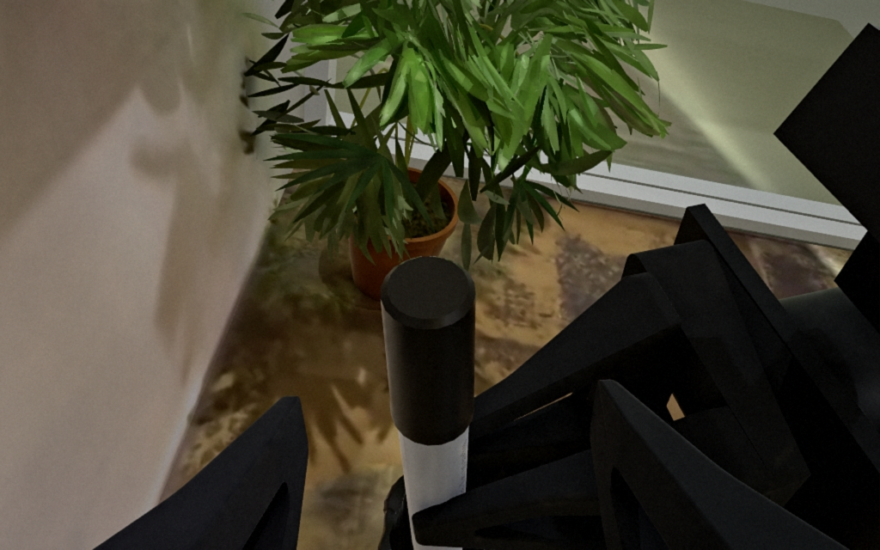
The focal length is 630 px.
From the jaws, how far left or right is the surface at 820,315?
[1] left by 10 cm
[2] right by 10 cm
2
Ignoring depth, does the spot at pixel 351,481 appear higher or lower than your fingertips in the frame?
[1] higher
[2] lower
2
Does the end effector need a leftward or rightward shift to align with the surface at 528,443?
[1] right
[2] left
1
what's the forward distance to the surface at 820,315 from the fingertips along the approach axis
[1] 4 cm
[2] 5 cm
2
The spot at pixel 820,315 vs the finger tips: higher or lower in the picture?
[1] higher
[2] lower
1
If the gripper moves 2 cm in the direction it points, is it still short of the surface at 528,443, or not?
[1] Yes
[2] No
1
